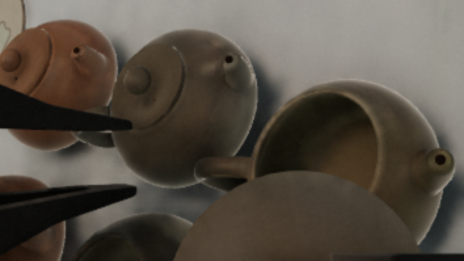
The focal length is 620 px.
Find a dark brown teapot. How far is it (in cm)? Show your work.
Position in the image: (214, 88)
Opposite edges: (129, 170), (237, 45)
Apparent span = sqrt((237 - 129)**2 + (170 - 45)**2) = 165 px
True span ~ 7.9 cm
Distance from the camera = focal length * true span / apparent span = 620 * 7.9 / 165 = 29.7 cm
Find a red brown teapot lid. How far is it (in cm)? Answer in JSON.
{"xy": [12, 74], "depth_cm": 35.3}
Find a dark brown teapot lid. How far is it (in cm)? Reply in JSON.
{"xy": [138, 84], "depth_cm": 28.3}
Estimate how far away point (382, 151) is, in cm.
21.9
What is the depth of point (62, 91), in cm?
34.3
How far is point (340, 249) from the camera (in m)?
0.135
